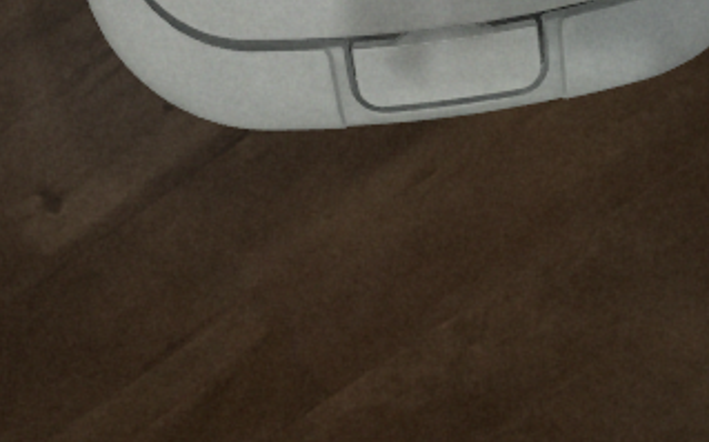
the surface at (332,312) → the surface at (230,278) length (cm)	11.9
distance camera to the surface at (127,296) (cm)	114.3
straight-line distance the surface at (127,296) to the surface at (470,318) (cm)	38.2
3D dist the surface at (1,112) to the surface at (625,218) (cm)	66.9
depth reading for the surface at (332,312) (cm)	113.4
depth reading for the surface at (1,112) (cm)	107.2
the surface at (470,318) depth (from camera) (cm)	112.6
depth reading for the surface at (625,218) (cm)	106.9
